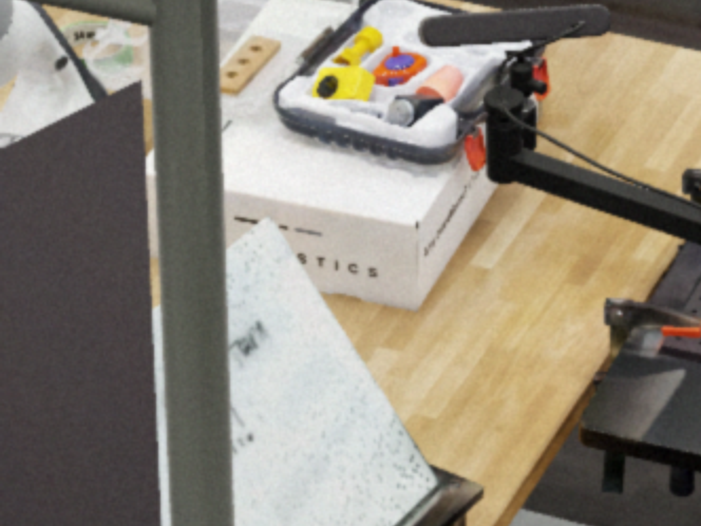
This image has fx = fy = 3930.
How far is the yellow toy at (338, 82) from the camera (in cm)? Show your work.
Real span: about 6.9 cm
Endpoints: (314, 81), (373, 85)
Apparent span = sqrt((373 - 314)^2 + (85 - 81)^2) = 59 px
Depth = focal length * real span / apparent span = 3930 * 6.9 / 59 = 459.6 cm
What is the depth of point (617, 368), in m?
4.082
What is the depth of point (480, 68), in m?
4.429
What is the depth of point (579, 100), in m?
4.674
